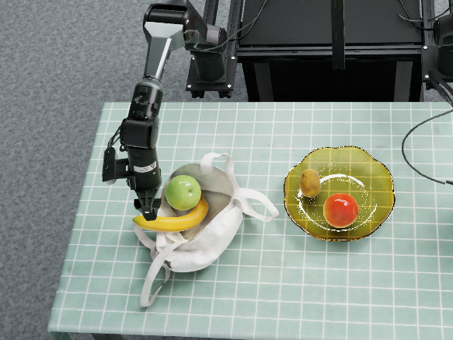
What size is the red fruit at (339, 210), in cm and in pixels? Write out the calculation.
True span: about 7.6 cm
Opposite edges: (324, 218), (356, 202)
Apparent span = sqrt((356 - 324)^2 + (218 - 202)^2) = 36 px
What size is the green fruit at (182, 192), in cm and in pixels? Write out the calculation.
True span: about 8.0 cm
Opposite edges: (165, 192), (201, 192)
Apparent span = 201 - 165 = 36 px
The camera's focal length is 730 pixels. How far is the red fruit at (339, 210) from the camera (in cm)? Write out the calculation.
Distance from the camera = focal length * true span / apparent span = 730 * 7.6 / 36 = 154.1 cm
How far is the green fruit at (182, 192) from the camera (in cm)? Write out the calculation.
Distance from the camera = focal length * true span / apparent span = 730 * 8.0 / 36 = 162.2 cm
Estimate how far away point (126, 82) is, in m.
2.934
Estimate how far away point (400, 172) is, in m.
1.668
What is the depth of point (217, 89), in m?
1.857
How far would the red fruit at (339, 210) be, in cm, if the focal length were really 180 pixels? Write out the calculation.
Distance from the camera = focal length * true span / apparent span = 180 * 7.6 / 36 = 38.0 cm
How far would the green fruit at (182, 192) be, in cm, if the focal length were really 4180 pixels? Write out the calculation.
Distance from the camera = focal length * true span / apparent span = 4180 * 8.0 / 36 = 928.9 cm
